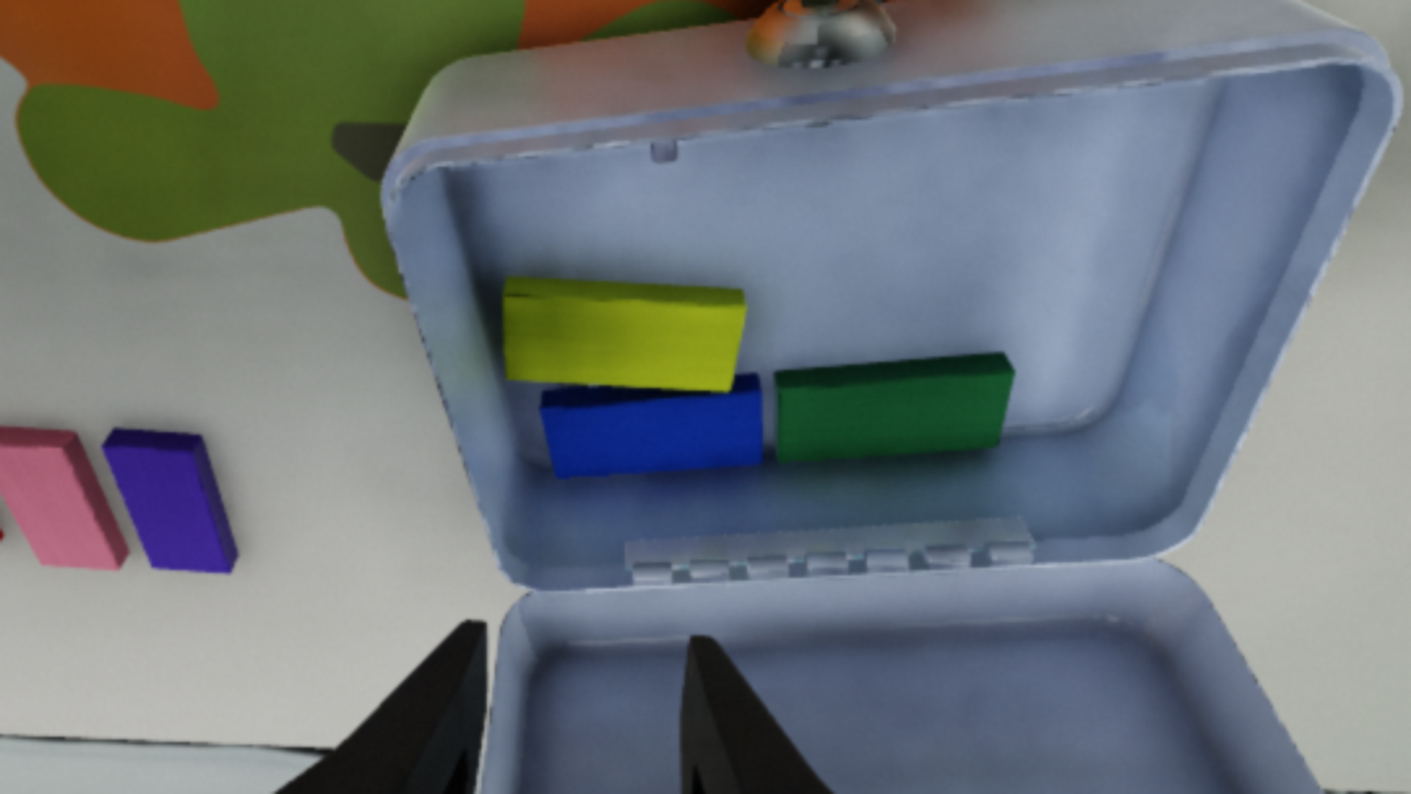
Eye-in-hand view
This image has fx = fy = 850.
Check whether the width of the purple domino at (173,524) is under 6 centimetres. Yes
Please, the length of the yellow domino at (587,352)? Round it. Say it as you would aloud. Four centimetres
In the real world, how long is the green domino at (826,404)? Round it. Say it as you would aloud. Five centimetres
